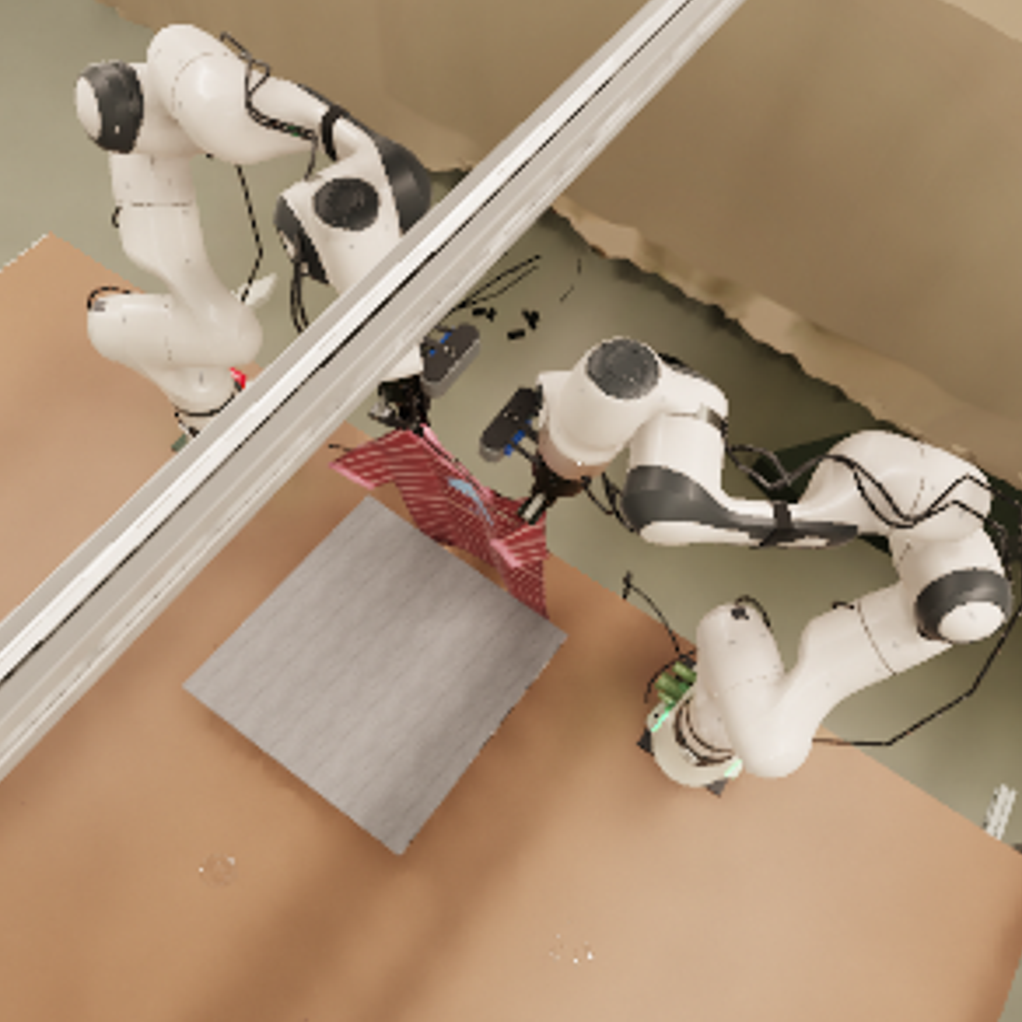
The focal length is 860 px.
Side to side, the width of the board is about 0.45 m.
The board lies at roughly 1.48 m from the camera.
